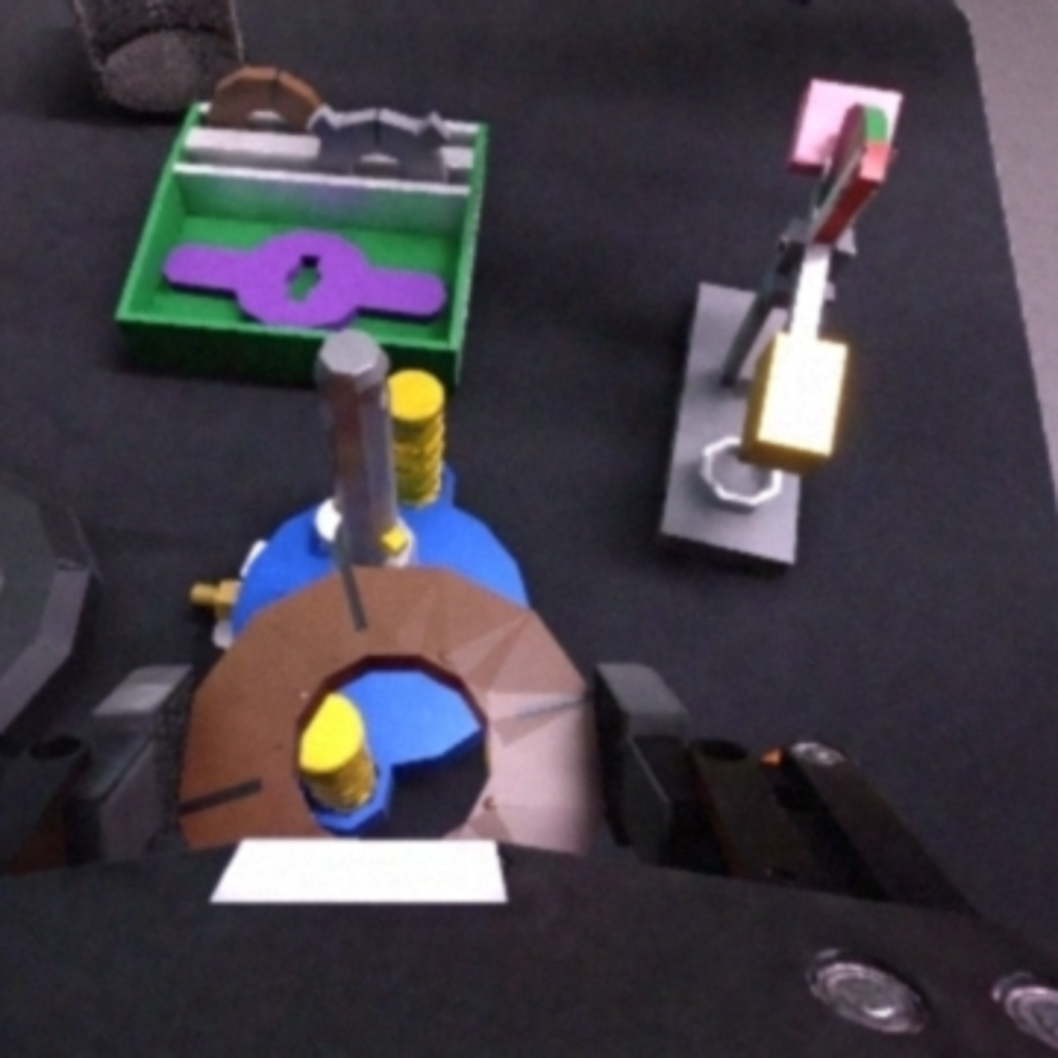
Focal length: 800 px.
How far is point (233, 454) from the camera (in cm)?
32.9
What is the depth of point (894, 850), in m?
0.068
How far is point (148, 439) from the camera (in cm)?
33.3
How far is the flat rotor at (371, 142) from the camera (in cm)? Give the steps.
True span ~ 5.1 cm
Edge pixels: (320, 139), (440, 148)
Apparent span = sqrt((440 - 320)**2 + (148 - 139)**2) = 120 px
Distance = focal length * true span / apparent span = 800 * 5.1 / 120 = 34.0 cm
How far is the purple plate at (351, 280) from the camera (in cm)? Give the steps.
True span ~ 11.9 cm
Edge pixels: (168, 282), (443, 282)
Apparent span = 443 - 168 = 275 px
Distance = focal length * true span / apparent span = 800 * 11.9 / 275 = 34.6 cm
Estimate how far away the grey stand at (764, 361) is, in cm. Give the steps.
True span ~ 16.7 cm
Edge pixels: (720, 560), (828, 82)
Apparent span = sqrt((828 - 720)**2 + (560 - 82)**2) = 490 px
Distance = focal length * true span / apparent span = 800 * 16.7 / 490 = 27.3 cm
